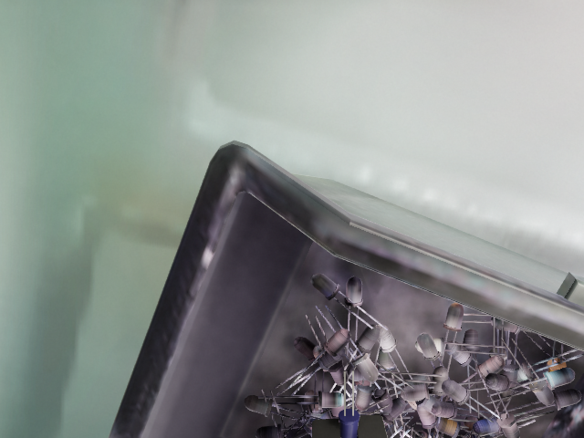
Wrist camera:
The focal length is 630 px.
* **point 472,394 depth value:** 8.2 inches
* **depth to point 297,399:** 8.3 inches
* **which nearer point 383,224 vs point 270,239:** point 383,224
